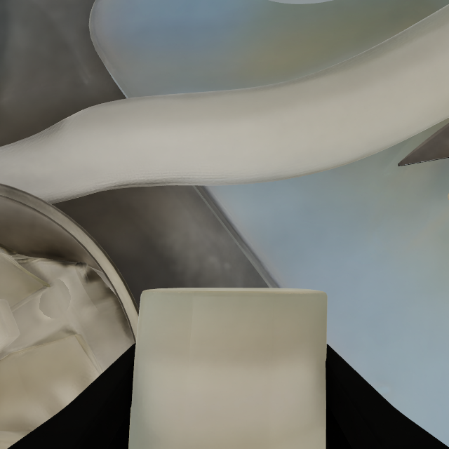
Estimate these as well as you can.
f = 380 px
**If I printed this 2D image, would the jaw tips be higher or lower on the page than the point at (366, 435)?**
The jaw tips are higher in the 2D image.

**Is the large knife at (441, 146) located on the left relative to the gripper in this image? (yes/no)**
no

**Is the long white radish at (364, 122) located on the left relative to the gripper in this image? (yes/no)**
no

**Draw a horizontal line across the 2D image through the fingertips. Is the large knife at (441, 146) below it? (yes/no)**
No.

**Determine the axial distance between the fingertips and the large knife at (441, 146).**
Looks like 12.3 centimetres.

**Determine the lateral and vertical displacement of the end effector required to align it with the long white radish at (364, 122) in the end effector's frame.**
The gripper should go 5.6 centimetres right and 4.8 centimetres up.

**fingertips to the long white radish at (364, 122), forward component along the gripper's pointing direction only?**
Roughly 8.7 centimetres.

